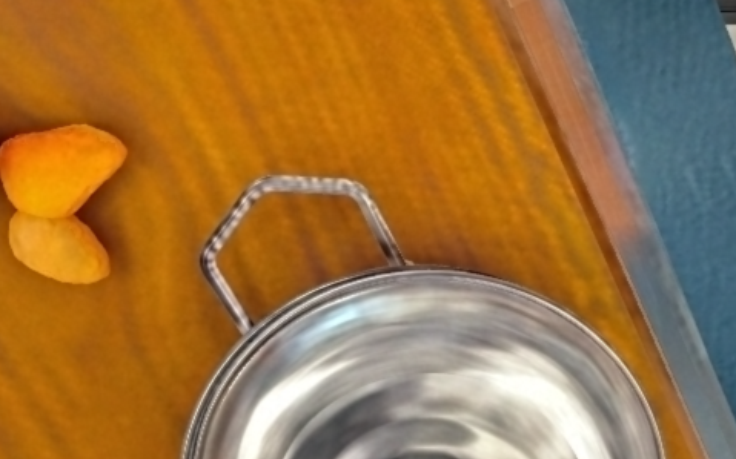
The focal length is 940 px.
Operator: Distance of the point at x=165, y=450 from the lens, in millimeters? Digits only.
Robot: 229
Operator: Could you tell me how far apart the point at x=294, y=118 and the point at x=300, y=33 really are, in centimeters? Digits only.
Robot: 1.9
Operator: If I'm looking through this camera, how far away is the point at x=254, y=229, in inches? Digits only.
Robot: 8.5
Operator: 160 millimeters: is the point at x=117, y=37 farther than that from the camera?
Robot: yep
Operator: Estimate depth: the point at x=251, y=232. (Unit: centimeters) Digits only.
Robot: 21.7
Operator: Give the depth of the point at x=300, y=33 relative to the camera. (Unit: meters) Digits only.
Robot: 0.206
